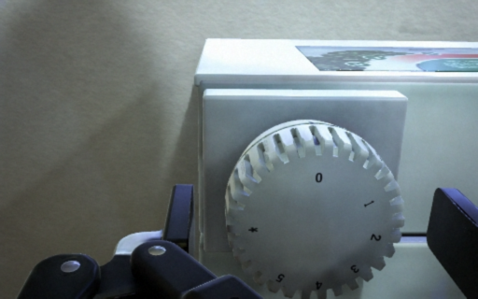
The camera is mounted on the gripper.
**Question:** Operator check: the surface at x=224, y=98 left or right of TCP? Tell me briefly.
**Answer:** left

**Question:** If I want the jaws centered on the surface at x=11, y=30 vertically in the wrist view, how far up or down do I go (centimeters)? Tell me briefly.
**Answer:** Move 3.8 cm up.

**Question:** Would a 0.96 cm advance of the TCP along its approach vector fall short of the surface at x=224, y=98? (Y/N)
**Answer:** Y.

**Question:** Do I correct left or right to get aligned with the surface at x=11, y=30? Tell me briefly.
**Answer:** Left.

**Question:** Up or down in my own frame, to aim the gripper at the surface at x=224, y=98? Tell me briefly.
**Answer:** Shift up.

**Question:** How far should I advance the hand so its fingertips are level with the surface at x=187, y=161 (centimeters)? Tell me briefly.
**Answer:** About 15.3 cm.

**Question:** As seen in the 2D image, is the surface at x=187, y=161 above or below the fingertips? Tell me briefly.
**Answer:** In the 2D image, the surface at x=187, y=161 is above the fingertips.

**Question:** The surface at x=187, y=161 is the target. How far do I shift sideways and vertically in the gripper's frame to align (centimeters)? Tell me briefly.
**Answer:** Move 5.4 cm left and 4.8 cm down.

